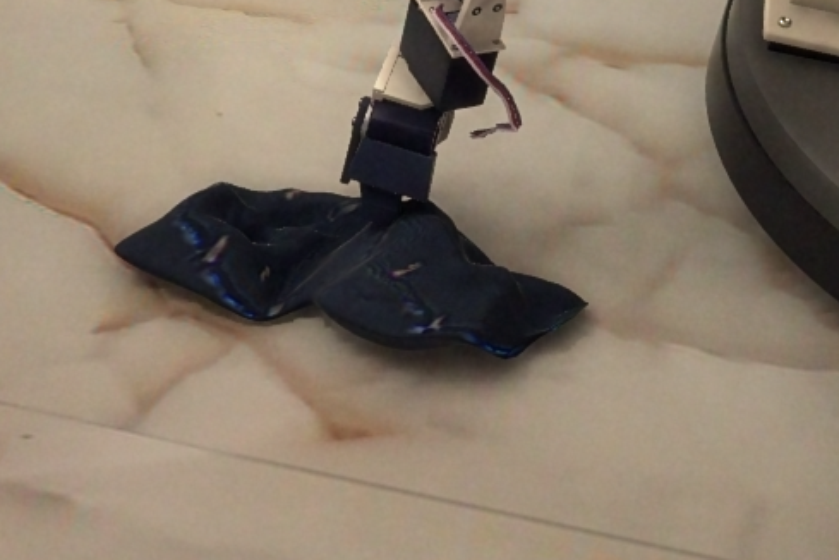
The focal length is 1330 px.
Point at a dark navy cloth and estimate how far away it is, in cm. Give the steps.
Pixel: (220, 248)
Endpoints: (115, 248), (569, 288)
Apparent span = √((569 − 115)² + (288 − 248)²) = 456 px
True span ≈ 22.0 cm
Depth = focal length × true span ÷ apparent span = 1330 × 22.0 ÷ 456 = 64.2 cm
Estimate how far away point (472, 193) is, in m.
0.700
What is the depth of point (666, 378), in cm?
62.7
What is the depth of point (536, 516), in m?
0.572
